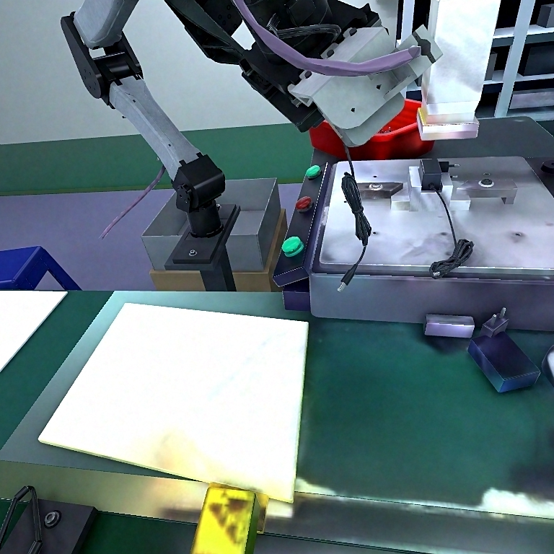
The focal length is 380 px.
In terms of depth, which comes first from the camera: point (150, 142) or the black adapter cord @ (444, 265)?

The black adapter cord @ (444, 265) is closer.

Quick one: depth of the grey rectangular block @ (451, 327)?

19.4 inches.

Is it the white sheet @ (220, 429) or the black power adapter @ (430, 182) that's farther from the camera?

The black power adapter is farther.

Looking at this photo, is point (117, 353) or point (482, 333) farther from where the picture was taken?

Point (117, 353) is the farther one.

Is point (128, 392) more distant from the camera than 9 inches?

yes

